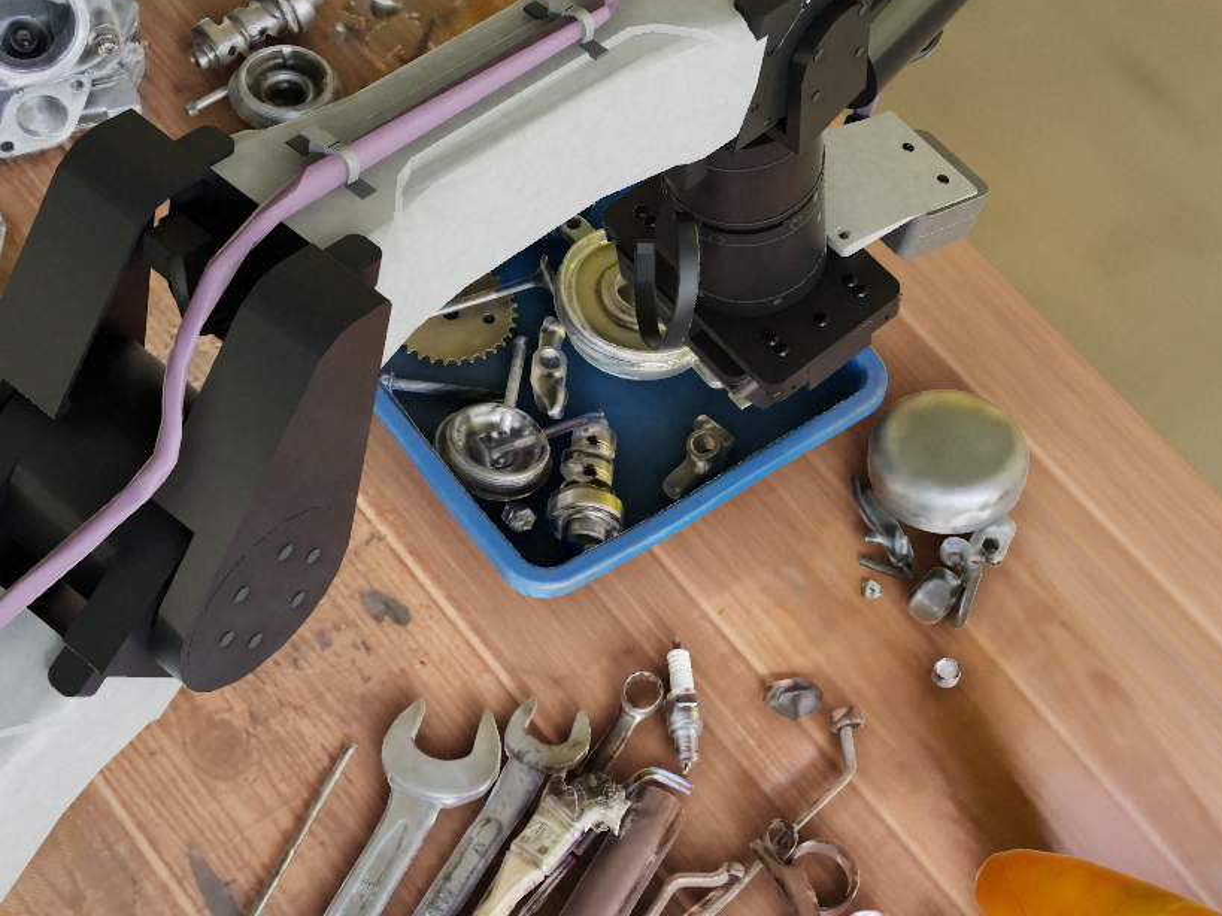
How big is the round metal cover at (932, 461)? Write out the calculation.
Actual size ~ 6.6 cm
Edges: (867, 461), (1029, 461)
Apparent size = 1029 - 867 = 162 px
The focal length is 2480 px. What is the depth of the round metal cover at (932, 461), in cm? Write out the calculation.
Depth = focal length * actual size / apparent size = 2480 * 6.6 / 162 = 101.0 cm
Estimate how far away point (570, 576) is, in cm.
96.3
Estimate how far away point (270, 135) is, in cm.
64.3
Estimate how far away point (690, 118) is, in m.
0.733
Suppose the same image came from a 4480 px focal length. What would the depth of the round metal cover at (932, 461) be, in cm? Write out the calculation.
Depth = focal length * actual size / apparent size = 4480 * 6.6 / 162 = 182.5 cm
